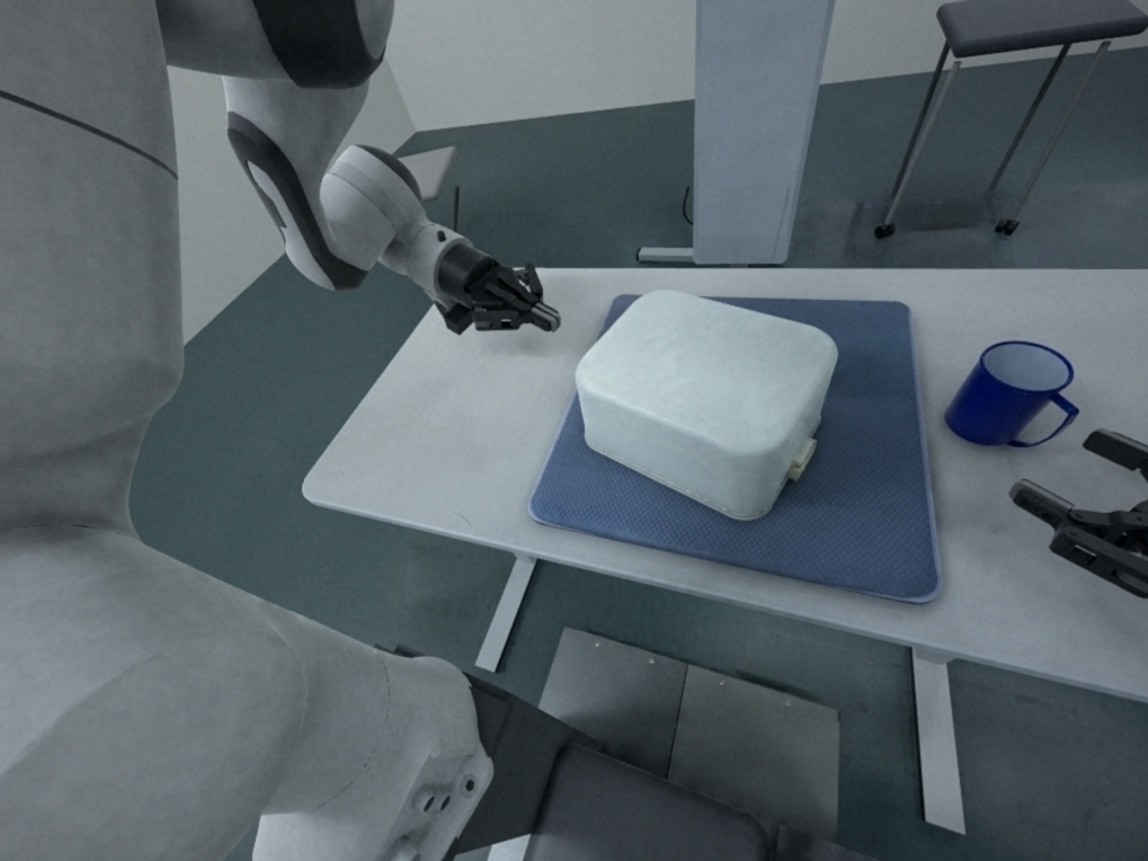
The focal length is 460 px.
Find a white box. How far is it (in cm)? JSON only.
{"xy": [702, 362], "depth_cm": 48.3}
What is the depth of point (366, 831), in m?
0.331
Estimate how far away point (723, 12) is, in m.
1.160
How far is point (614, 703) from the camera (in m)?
1.051
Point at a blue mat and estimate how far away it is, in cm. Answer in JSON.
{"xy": [825, 529], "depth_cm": 47.1}
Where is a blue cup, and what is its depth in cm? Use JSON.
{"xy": [1009, 401], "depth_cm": 45.6}
